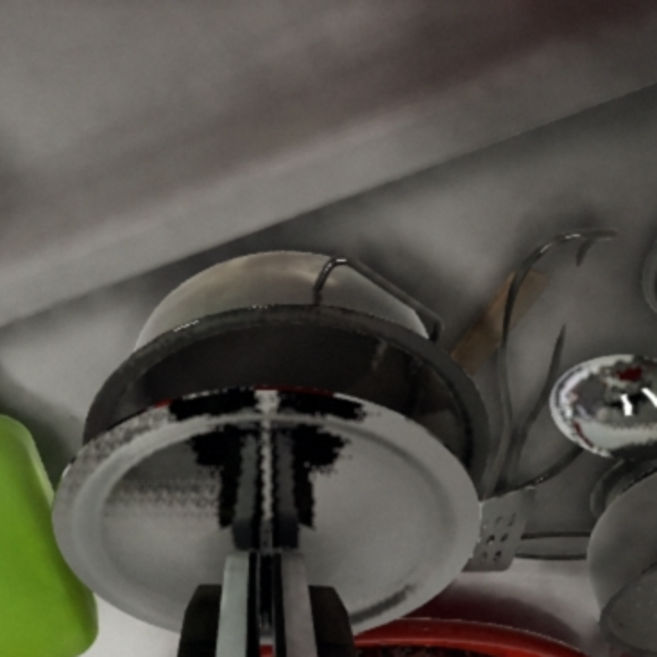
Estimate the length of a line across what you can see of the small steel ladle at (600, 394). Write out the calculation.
Physical size ≈ 3.1 cm
Endpoints: (593, 359), (615, 458)
Size in pixels = √((615 - 593)² + (458 - 359)²) = 101 px
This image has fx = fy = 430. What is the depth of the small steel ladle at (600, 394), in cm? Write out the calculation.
Distance = focal length · physical size / size in pixels = 430 · 3.1 / 101 = 13.2 cm
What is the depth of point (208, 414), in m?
0.08
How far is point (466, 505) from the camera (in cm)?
9.3
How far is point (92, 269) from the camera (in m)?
0.08
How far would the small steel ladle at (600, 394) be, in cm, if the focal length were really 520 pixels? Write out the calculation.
Distance = focal length · physical size / size in pixels = 520 · 3.1 / 101 = 16.0 cm
